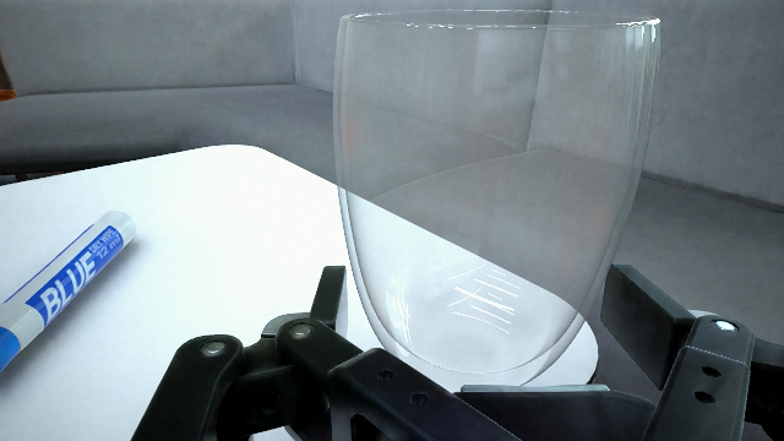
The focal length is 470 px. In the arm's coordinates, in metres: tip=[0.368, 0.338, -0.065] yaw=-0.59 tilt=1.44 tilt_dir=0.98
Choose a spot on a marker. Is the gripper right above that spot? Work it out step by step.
Marker: at (67, 278)
Spot straight below the gripper: (464, 324)
Offset right in the image ≈ -0.163 m
Offset up in the image ≈ 0.026 m
Image right, in the arm's axes = (cos(yaw), sin(yaw)) = (cos(-0.59), sin(-0.59)) = (0.831, -0.556)
Image up, in the arm's axes = (-sin(yaw), cos(yaw)) = (0.556, 0.831)
Move = offset right × image right + offset up × image up = -0.163 × (0.831, -0.556) + 0.026 × (0.556, 0.831) = (-0.121, 0.112) m
New position = tip + move = (0.368, 0.338) + (-0.121, 0.112) = (0.247, 0.450) m
Distance to move = √((-0.121)² + 0.112²) = 0.165 m
Lined up (within 0.02 m)? 0.165 ≥ 0.02, so no
